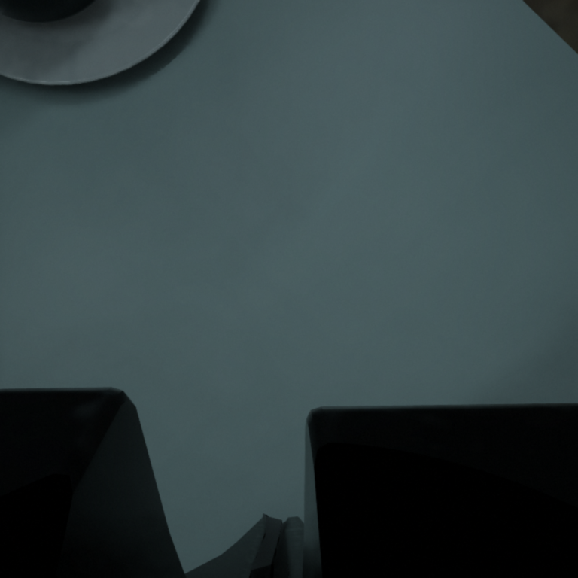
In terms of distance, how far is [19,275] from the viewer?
21.4 centimetres

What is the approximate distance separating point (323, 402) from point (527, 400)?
8.6cm

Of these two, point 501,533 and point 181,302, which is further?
point 181,302

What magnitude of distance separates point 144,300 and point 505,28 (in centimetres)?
20.3

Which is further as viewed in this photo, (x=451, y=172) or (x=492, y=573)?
(x=451, y=172)

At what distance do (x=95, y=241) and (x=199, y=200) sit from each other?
0.160ft

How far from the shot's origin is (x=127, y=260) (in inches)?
8.46

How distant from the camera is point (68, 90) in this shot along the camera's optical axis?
0.22m

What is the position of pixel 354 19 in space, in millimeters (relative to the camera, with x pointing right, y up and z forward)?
(30, 123, 226)

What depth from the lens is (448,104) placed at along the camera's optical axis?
221 millimetres

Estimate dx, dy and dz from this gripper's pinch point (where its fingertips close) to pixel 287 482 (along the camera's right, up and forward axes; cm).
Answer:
(0.2, -2.7, 8.8)

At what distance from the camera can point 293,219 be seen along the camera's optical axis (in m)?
0.22

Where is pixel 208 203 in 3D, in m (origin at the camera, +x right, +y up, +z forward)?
(-0.035, 0.038, 0.217)

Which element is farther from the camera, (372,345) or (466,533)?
(372,345)

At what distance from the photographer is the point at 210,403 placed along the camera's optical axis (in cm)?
20.8

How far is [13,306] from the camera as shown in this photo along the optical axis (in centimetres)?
21.3

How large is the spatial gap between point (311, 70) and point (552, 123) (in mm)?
110

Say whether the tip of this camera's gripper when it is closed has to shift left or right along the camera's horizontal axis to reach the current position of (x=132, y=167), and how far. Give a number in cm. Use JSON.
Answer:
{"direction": "left", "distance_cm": 6.7}

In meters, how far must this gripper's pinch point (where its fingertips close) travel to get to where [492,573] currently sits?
0.10

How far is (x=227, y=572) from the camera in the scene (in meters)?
0.07

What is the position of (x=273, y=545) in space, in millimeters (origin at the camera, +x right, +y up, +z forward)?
(-3, -43, 83)

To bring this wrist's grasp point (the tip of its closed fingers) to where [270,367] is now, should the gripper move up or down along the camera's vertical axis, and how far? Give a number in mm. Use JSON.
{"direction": "up", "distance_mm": 20}

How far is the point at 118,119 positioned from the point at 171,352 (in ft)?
0.35

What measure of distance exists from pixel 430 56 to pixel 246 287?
0.439ft

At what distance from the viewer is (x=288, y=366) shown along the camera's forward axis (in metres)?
0.21
